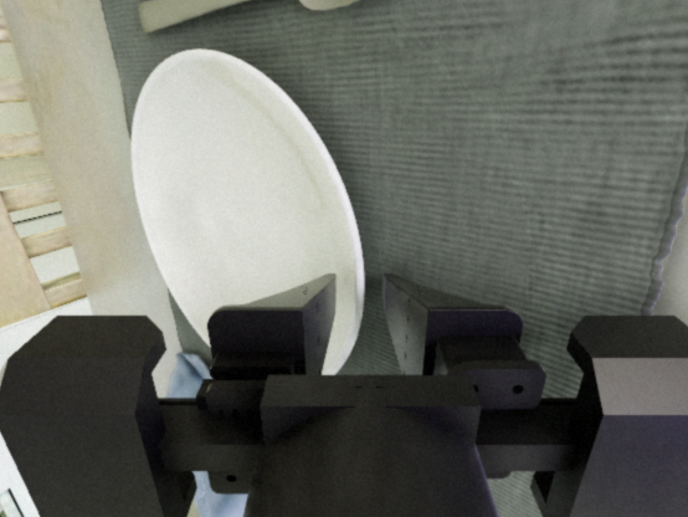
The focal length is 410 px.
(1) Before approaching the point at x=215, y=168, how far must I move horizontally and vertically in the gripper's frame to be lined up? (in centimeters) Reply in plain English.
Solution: The alignment correction needed for the point at x=215, y=168 in the tool frame is 8.5 cm left and 3.6 cm up.
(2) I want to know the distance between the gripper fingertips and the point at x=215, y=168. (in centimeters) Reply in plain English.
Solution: 11.7 cm, roughly.
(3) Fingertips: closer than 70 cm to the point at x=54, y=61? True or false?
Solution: true
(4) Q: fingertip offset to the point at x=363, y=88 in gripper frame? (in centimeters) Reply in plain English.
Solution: Travel 0.1 cm right, 8.5 cm up and 1.5 cm forward.
